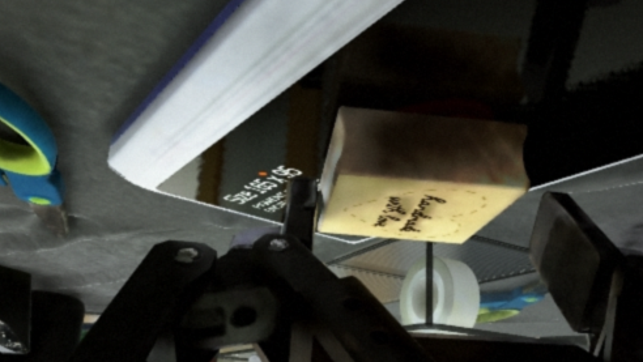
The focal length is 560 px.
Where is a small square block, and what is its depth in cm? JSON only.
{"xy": [417, 188], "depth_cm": 14.2}
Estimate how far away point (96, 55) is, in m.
0.17
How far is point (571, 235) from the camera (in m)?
0.14
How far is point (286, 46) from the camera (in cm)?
12.8
